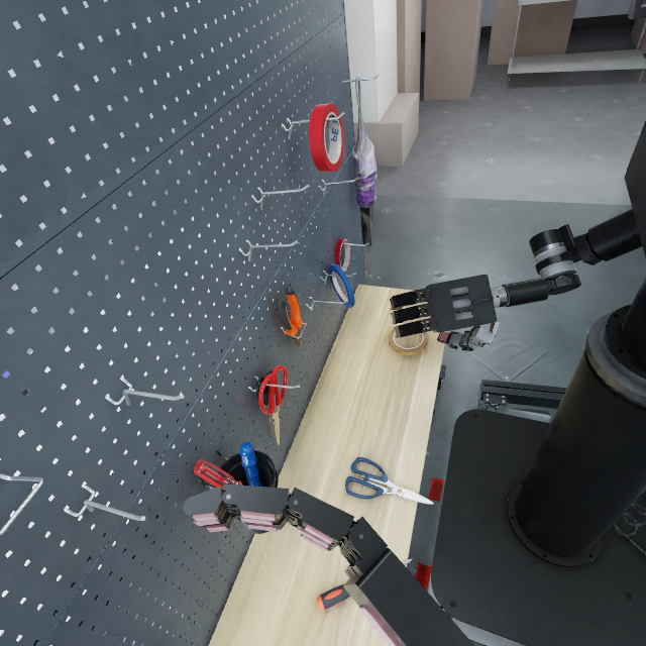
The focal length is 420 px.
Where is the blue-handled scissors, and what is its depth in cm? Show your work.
Position in the image: (406, 495)
Edges: (363, 478), (432, 501)
Size in the image = sqrt((432 - 363)^2 + (501 - 478)^2) = 73 px
Physical size ≈ 14.6 cm
Distance from the camera = focal length * physical size / size in the image = 420 * 14.6 / 73 = 84.0 cm
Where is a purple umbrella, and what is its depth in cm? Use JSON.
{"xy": [362, 143], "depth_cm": 105.4}
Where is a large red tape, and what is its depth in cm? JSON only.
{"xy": [336, 132], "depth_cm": 75.8}
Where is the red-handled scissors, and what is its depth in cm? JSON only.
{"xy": [274, 414], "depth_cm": 78.3}
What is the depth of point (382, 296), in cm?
129.2
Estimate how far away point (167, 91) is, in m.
0.460
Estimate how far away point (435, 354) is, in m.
1.099
